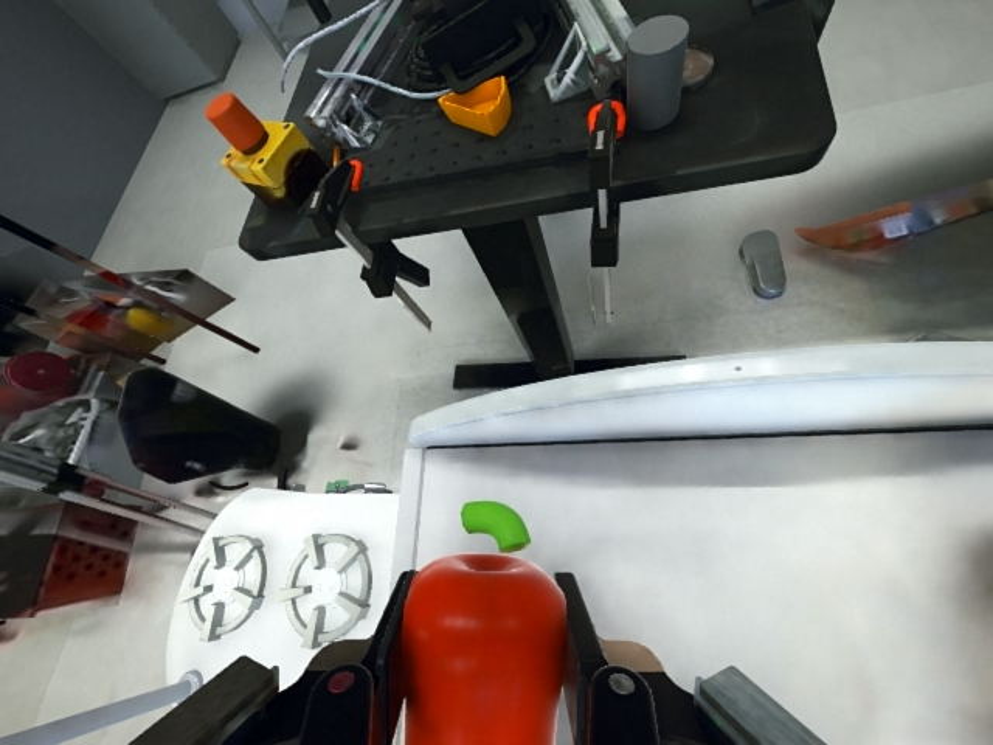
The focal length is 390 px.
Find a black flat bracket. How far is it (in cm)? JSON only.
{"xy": [497, 20], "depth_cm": 37.9}
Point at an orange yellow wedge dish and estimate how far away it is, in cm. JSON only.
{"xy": [487, 118], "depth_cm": 37.1}
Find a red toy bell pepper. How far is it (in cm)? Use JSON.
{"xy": [498, 668], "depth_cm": 8.9}
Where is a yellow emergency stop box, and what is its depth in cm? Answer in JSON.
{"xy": [267, 148], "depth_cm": 40.8}
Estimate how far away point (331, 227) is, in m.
0.379
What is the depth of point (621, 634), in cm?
12.9
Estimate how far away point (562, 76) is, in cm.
37.6
